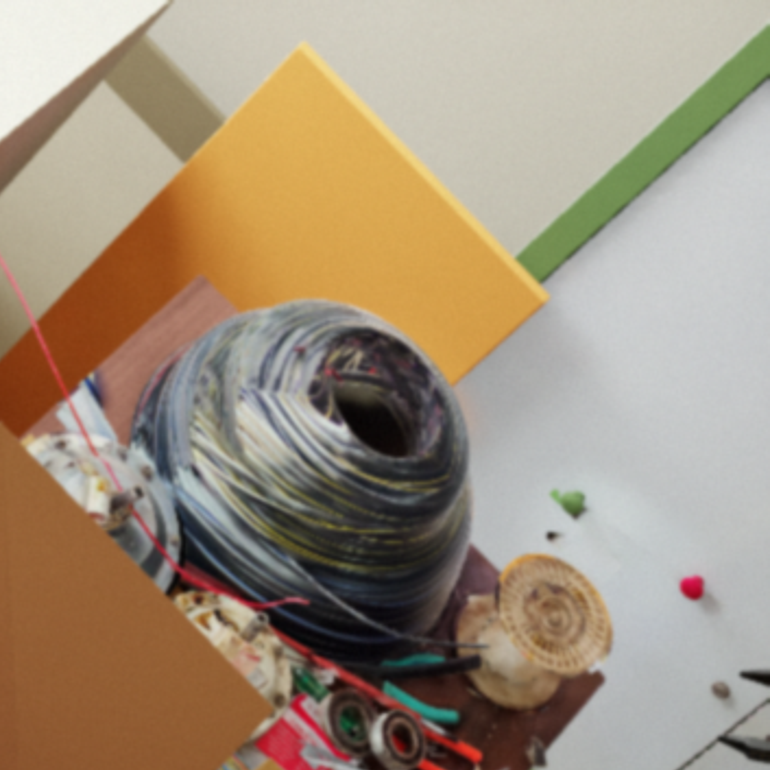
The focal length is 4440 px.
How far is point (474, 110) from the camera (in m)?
5.651
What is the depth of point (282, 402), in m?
4.434
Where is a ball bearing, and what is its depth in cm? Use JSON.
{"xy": [408, 731], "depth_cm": 454.1}
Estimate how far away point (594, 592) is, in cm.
467.9
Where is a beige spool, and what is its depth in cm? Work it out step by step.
Location: (561, 638)
Edges: (468, 682), (593, 585)
Size in pixels = √((593 - 468)² + (682 - 585)²) = 158 px
Physical size ≈ 16.9 cm
Depth = focal length · physical size / size in pixels = 4440 · 16.9 / 158 = 474.9 cm
